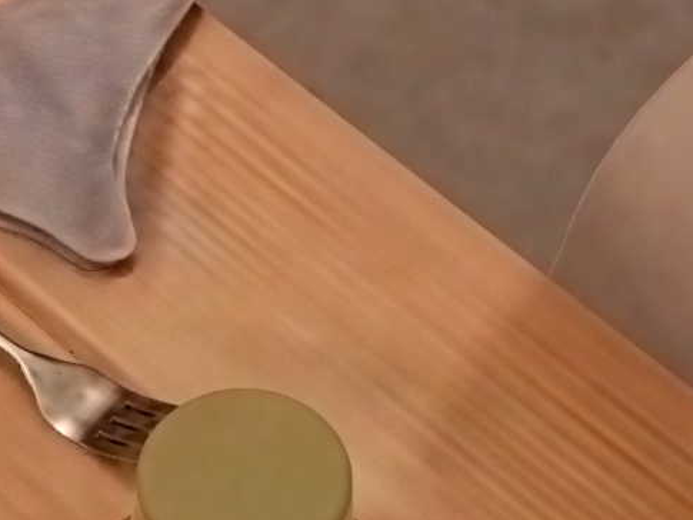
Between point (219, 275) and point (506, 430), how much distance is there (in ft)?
0.393

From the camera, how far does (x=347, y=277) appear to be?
3.314 feet

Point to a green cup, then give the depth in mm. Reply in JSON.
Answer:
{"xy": [230, 499], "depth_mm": 773}

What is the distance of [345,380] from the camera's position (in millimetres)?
982

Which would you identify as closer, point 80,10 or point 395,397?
point 395,397

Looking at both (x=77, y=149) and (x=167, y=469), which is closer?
(x=167, y=469)

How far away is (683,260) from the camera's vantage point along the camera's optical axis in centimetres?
127.9

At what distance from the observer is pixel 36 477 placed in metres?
0.950

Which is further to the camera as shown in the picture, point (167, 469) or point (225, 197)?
point (225, 197)

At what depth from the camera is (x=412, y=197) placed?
103.4 cm

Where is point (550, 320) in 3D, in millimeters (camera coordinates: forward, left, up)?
(1003, -73, -22)

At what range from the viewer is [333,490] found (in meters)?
0.776

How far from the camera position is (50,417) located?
961mm

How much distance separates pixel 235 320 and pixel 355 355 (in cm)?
4.5

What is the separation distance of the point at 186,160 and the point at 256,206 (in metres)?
0.034

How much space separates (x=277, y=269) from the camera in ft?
3.316

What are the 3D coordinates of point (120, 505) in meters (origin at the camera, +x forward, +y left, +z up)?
(0.945, 0.076, -0.083)

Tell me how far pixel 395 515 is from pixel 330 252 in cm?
11.4
